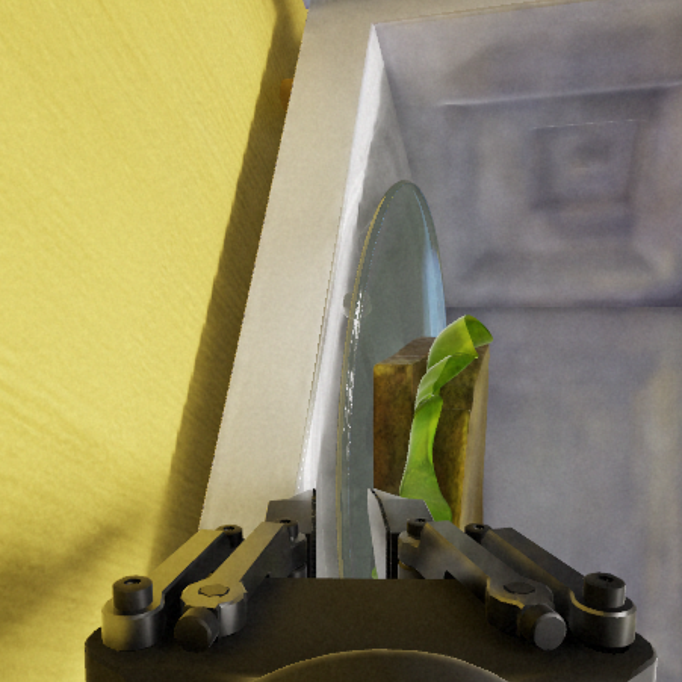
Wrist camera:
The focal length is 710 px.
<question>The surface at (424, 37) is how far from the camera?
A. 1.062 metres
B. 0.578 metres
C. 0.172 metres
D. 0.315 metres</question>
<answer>D</answer>
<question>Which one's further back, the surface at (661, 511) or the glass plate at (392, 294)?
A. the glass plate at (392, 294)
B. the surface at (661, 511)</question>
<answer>B</answer>
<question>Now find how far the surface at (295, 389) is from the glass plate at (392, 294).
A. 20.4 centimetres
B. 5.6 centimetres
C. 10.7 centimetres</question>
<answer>C</answer>
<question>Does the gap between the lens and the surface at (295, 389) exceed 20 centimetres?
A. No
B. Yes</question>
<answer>B</answer>
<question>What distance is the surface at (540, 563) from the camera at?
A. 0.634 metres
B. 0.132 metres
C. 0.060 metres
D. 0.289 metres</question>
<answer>B</answer>
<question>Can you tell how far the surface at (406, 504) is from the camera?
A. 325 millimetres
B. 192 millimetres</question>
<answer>B</answer>
